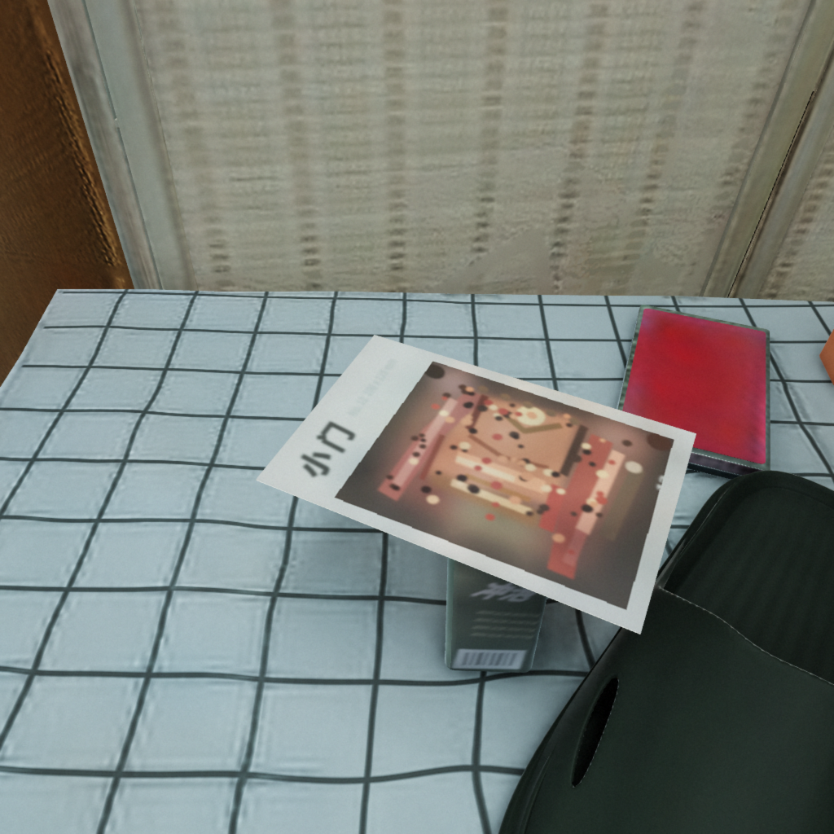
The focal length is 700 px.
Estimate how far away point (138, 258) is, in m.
0.504
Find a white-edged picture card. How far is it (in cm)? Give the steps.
Location: (458, 474)
Opposite edges: (324, 396), (668, 534)
Size in pixels = sqrt((668 - 324)**2 + (534 - 396)**2) = 371 px
True size ~ 13.8 cm
Depth = focal length * true size / size in pixels = 700 * 13.8 / 371 = 26.0 cm
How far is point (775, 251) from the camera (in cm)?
58.4
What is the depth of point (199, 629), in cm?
29.8
